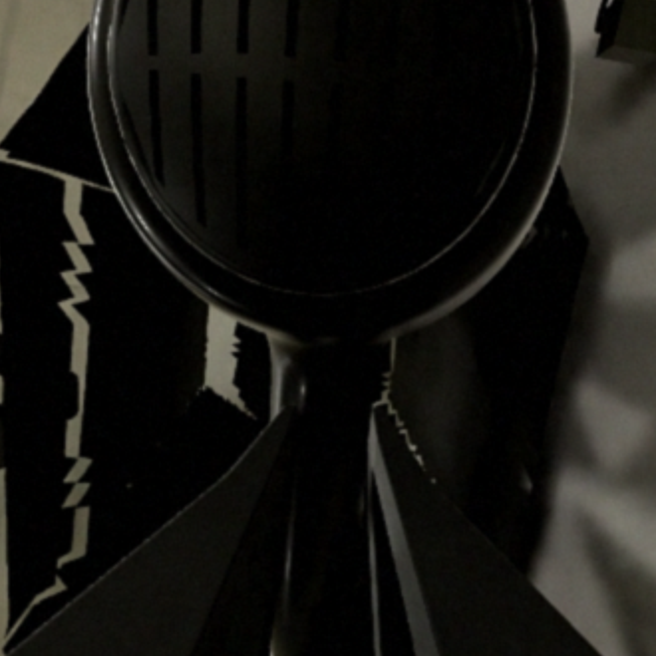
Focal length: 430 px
which one is more distant the point at (499, 531) or the point at (277, 545)
The point at (499, 531)
Estimate depth: the point at (267, 631). In cm, please.
8.2 centimetres
From where this photo was taken, how far away is the point at (370, 330) (cm)?
6.3 centimetres
What's the range from the camera to the point at (531, 428) (cm)?
12.3 centimetres
